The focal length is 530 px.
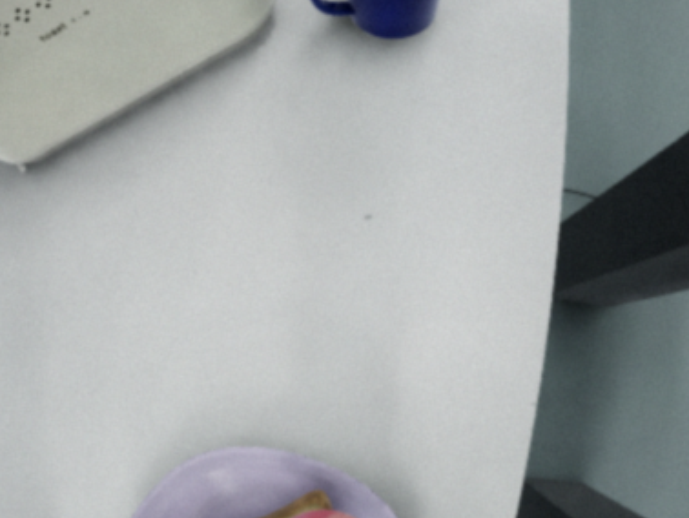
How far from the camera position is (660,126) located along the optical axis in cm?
104.4

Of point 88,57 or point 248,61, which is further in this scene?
point 248,61

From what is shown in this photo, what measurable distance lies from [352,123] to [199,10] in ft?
0.42

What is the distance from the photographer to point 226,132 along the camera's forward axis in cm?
36.0

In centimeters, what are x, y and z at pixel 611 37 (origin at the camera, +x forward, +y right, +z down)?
(109.1, 63.0, -55.4)

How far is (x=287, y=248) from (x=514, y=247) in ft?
0.49

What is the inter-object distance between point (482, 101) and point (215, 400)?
27.3 cm

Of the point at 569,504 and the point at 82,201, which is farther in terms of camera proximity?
the point at 569,504

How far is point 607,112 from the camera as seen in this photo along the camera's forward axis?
105.4 cm

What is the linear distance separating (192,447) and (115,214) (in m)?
0.17

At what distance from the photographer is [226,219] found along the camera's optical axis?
1.141ft

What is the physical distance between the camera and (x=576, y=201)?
3.339 feet

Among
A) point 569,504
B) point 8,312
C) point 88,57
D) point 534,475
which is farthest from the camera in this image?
point 534,475

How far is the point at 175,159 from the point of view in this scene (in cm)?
35.8

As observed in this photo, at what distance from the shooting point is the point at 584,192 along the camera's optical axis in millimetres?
1021

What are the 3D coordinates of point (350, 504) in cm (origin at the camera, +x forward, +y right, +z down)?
(29.6, 0.3, 14.8)

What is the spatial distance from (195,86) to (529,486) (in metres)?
0.84

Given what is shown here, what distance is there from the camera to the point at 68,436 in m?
0.33

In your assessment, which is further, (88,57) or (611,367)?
(611,367)

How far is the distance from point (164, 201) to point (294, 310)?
12.0 cm

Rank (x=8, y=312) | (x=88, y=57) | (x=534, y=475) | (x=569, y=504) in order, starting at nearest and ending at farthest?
(x=88, y=57)
(x=8, y=312)
(x=569, y=504)
(x=534, y=475)

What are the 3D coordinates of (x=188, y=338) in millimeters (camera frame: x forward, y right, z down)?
(334, -103, 51)

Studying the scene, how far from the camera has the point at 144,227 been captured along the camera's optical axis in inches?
13.78
